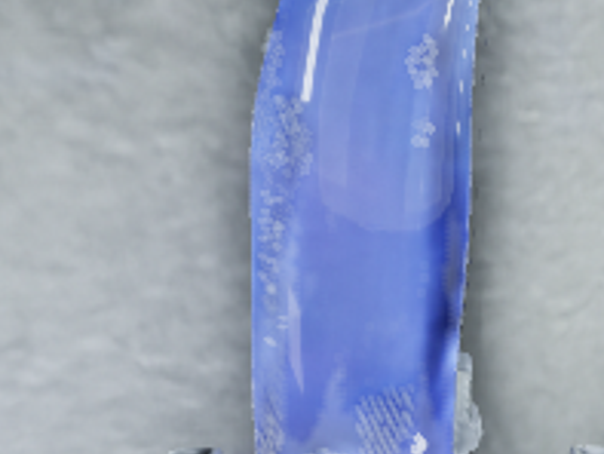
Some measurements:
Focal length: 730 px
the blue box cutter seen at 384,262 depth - 0.108 m
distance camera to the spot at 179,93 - 0.115 m
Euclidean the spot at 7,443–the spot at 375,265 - 0.074 m
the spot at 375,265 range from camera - 0.108 m
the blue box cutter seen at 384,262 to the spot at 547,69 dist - 0.039 m
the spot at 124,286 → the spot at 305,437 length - 0.038 m
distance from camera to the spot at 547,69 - 0.109 m
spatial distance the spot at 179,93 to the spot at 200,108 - 0.004 m
